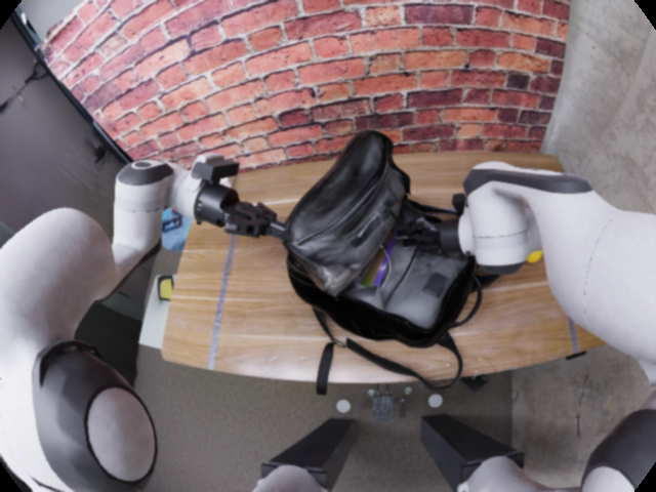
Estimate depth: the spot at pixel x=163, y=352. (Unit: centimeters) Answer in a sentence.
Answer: From the viewpoint of this photo, the spot at pixel x=163, y=352 is 72.5 cm away.
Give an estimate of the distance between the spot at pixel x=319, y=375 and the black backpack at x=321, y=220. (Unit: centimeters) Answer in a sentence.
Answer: A straight line from the spot at pixel x=319, y=375 to the black backpack at x=321, y=220 would be 40.2 cm long.
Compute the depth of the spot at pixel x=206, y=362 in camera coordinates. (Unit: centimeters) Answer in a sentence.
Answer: From the look of it, the spot at pixel x=206, y=362 is 68.9 cm from the camera.
